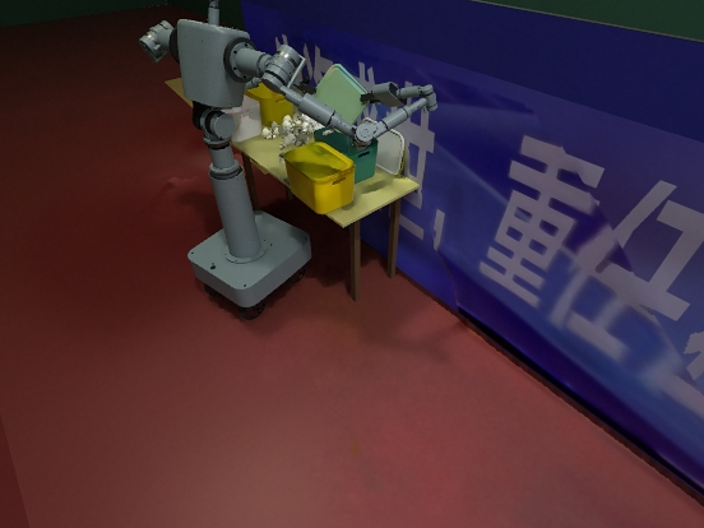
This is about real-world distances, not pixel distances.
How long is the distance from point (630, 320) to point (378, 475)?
3.893ft

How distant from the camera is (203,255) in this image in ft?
7.396

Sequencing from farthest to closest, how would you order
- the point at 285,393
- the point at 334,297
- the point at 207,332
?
the point at 334,297 → the point at 207,332 → the point at 285,393

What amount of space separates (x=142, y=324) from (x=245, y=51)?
1646 mm

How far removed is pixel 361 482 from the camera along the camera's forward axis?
1717 millimetres

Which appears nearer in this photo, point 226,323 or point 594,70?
point 594,70

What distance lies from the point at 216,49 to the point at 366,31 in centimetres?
71.8

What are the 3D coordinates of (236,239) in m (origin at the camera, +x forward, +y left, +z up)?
(2.130, 0.611, 0.133)

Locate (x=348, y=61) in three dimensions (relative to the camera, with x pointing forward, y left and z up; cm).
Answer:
(201.6, 1.6, 103.9)

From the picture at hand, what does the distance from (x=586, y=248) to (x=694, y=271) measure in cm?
32.9

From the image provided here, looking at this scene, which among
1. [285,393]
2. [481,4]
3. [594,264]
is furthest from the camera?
[285,393]

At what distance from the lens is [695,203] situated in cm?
113.5

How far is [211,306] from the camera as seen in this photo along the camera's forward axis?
243.9cm

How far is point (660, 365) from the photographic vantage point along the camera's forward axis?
147.8cm

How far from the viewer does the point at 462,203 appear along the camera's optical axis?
1877mm

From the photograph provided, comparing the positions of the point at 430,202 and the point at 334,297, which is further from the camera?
the point at 334,297

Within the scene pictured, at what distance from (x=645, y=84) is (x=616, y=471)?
1.564 m

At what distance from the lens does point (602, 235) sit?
55.63 inches

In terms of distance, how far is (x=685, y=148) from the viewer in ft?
3.577

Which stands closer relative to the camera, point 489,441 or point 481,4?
point 481,4

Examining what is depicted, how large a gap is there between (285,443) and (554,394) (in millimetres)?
1324

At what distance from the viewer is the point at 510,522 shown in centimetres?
160.0

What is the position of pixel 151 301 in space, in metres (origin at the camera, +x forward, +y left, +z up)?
(2.478, 1.224, -0.227)
